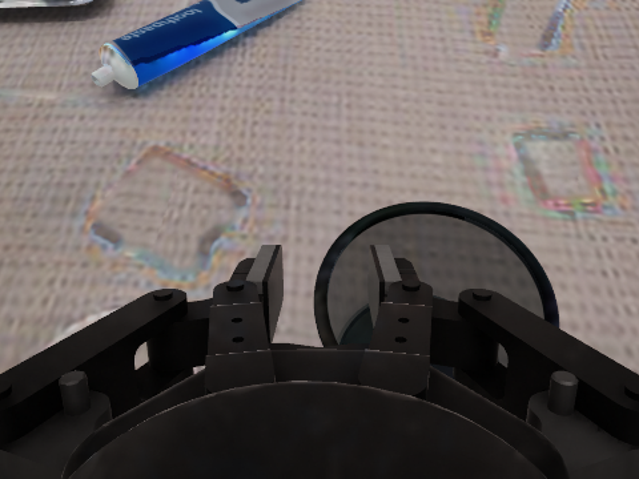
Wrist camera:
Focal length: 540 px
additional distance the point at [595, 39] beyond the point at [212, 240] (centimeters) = 9.0
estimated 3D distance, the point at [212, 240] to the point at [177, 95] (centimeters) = 12.7
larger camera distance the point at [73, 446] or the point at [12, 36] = point at [12, 36]
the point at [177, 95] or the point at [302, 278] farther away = point at [177, 95]
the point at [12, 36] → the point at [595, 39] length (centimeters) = 44.9
